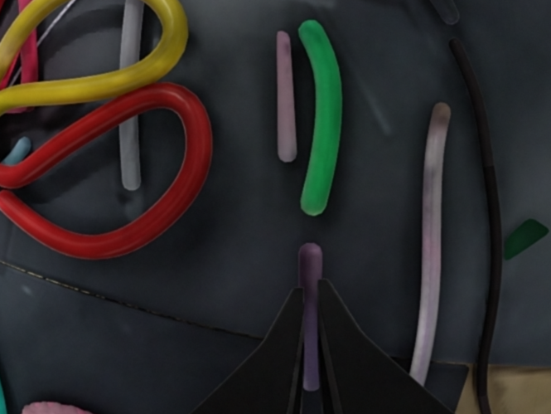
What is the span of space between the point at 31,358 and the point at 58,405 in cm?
2.6

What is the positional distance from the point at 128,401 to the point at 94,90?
13.4 centimetres

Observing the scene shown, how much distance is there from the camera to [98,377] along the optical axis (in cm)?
15.7

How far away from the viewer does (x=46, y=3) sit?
0.117 meters

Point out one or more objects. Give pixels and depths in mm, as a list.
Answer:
- pale pinkish rod (430, 174): 127 mm

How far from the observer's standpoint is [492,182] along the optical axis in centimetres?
12.6

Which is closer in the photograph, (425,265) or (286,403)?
(286,403)

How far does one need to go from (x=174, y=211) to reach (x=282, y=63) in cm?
6.1

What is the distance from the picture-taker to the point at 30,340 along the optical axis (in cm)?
15.9

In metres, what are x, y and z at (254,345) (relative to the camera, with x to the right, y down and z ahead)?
(-0.009, 0.054, 0.147)

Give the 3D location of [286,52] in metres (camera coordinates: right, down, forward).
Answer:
(0.003, -0.051, 0.123)

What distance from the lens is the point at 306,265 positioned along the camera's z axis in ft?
0.363

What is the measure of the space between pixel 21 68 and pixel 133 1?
0.213ft

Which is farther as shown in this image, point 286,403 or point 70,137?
point 70,137

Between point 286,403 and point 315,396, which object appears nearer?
point 286,403

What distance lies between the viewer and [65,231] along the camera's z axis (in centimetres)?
13.2

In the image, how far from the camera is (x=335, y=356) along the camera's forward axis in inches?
2.69

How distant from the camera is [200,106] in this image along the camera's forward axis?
0.396 feet
